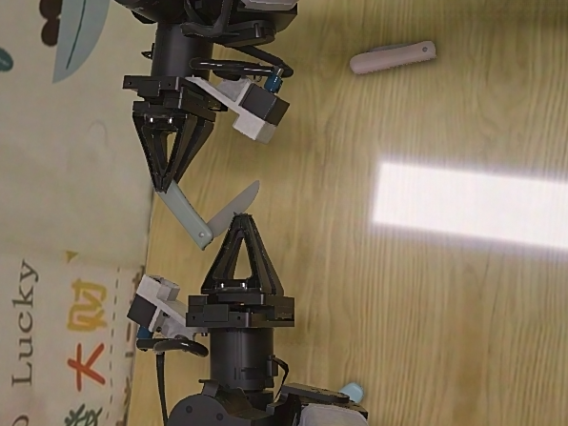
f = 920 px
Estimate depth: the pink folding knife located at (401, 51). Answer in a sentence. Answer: That's 38.8 inches.
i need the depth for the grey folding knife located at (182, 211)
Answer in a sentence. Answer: That's 34.0 inches.
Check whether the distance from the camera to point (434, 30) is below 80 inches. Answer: Yes.
